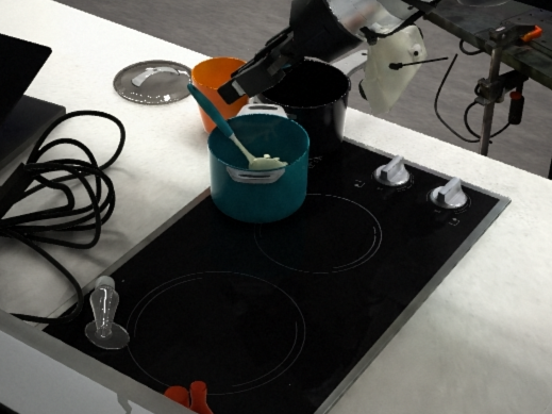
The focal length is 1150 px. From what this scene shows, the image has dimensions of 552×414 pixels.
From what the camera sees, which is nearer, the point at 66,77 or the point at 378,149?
the point at 378,149

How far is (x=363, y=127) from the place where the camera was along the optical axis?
1455 mm

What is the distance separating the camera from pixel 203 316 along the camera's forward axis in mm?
1160

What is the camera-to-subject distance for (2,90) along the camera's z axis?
135.9 cm

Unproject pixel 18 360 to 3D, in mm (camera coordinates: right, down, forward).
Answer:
(-226, 134, 1011)

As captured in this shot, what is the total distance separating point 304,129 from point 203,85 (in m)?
0.14

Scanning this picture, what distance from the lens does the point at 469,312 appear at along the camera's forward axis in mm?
1178

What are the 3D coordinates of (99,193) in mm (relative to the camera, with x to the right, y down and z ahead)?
(-199, -16, 1293)

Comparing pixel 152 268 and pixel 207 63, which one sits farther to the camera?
pixel 207 63

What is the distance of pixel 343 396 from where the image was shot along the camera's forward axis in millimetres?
1081

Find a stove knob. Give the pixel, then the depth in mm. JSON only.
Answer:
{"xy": [397, 169], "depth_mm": 1353}

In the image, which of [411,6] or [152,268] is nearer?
[411,6]

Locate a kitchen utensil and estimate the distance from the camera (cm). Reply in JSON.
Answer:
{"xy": [251, 159], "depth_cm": 130.2}

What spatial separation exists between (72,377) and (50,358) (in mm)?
26

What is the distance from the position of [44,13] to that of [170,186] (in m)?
0.48

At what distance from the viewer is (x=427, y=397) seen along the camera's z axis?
108.1cm

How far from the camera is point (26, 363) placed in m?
1.01

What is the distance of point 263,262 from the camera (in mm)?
1230

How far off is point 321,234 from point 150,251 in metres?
0.19
